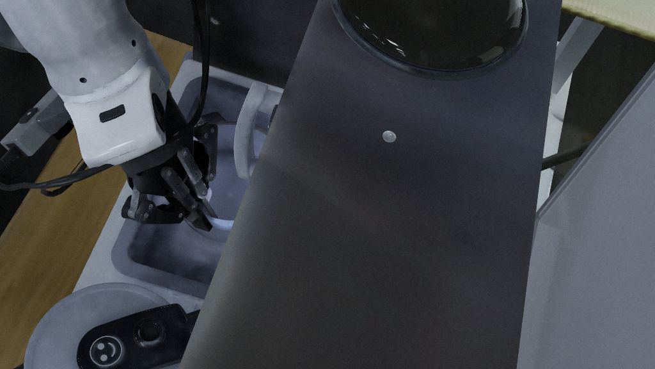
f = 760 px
Could you check if point (188, 131) is closer to the camera than 40 in? (yes/no)
Yes.

Could you check if point (196, 221) is closer to the camera than 70 in? (yes/no)
Yes.

Could you check if point (16, 0) is closer to the camera than 10 in? (yes/no)
No.

Could you check if point (150, 61) is closer to the camera than 40 in? (yes/no)
Yes.

Could you check if point (114, 305) is closer to the camera than 40 in? (yes/no)
Yes.

